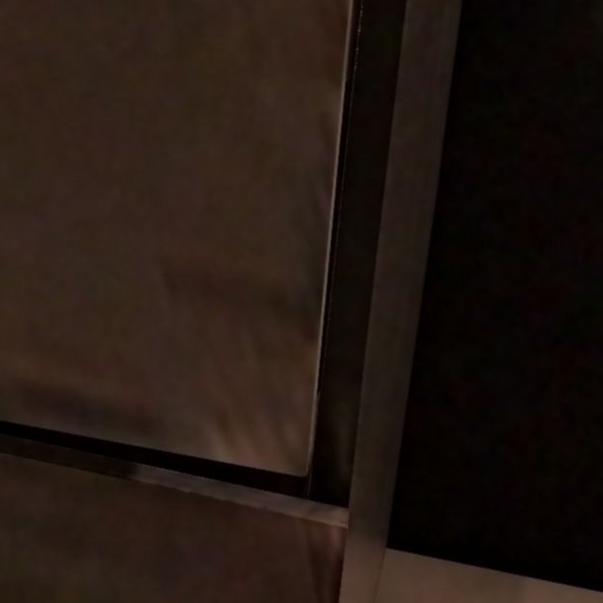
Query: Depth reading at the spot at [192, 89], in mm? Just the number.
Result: 276
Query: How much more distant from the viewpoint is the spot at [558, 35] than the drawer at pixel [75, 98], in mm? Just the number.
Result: 807
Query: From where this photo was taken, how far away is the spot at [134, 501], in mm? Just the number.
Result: 524
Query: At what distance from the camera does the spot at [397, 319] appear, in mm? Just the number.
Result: 703
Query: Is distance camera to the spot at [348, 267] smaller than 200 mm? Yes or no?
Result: no
